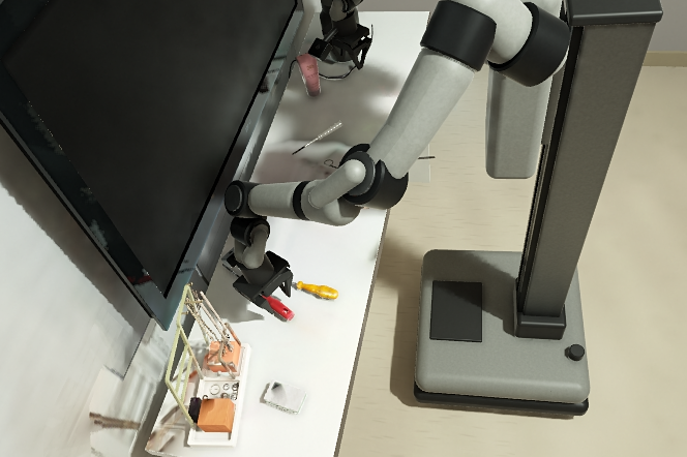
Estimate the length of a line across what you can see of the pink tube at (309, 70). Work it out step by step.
True size ≈ 10.5 cm
Edge pixels: (303, 53), (316, 89)
Size in the image = sqrt((316 - 303)^2 + (89 - 53)^2) = 38 px
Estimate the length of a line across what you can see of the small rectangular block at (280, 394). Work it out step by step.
True size ≈ 7.5 cm
Edge pixels: (267, 389), (304, 404)
Size in the image = sqrt((304 - 267)^2 + (404 - 389)^2) = 40 px
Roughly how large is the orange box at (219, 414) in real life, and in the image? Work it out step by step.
True size ≈ 6.3 cm
Edge pixels: (198, 414), (233, 415)
Size in the image = sqrt((233 - 198)^2 + (415 - 414)^2) = 35 px
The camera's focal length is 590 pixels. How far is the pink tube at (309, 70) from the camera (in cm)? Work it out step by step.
Depth = focal length * true size / size in the image = 590 * 10.5 / 38 = 163.0 cm
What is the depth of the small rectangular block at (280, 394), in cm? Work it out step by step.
Depth = focal length * true size / size in the image = 590 * 7.5 / 40 = 110.6 cm
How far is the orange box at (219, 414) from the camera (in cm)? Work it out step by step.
Depth = focal length * true size / size in the image = 590 * 6.3 / 35 = 106.2 cm
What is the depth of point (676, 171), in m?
2.161
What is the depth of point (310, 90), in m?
1.572
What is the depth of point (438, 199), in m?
2.259
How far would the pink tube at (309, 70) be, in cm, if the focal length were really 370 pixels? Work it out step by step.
Depth = focal length * true size / size in the image = 370 * 10.5 / 38 = 102.2 cm
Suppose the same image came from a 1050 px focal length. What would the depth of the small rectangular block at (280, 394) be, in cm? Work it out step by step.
Depth = focal length * true size / size in the image = 1050 * 7.5 / 40 = 196.9 cm
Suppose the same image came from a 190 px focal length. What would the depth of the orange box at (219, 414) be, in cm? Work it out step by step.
Depth = focal length * true size / size in the image = 190 * 6.3 / 35 = 34.2 cm
